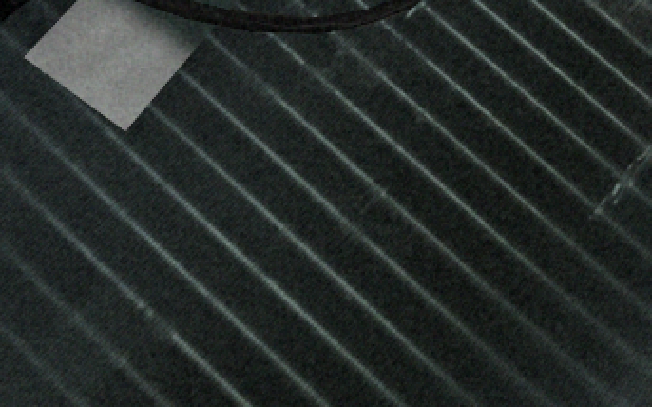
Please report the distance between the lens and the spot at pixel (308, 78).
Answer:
0.501 metres
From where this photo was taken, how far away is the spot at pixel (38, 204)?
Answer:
0.450 metres
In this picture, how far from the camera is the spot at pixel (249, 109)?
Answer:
0.488 metres
